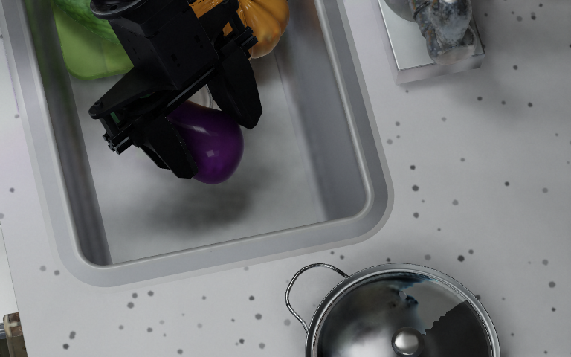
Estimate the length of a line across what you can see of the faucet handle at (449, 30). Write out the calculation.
Real span ≈ 2.7 cm
Endpoints: (422, 35), (471, 27)
Span in pixels = √((471 − 422)² + (35 − 27)²) = 50 px
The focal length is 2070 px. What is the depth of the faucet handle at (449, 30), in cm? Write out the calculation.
Depth = focal length × real span / span in pixels = 2070 × 2.7 / 50 = 111.8 cm
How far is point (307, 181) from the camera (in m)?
1.18
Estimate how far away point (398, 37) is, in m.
1.13
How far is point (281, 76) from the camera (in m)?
1.21
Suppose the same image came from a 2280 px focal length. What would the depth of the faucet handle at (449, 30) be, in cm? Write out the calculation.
Depth = focal length × real span / span in pixels = 2280 × 2.7 / 50 = 123.1 cm
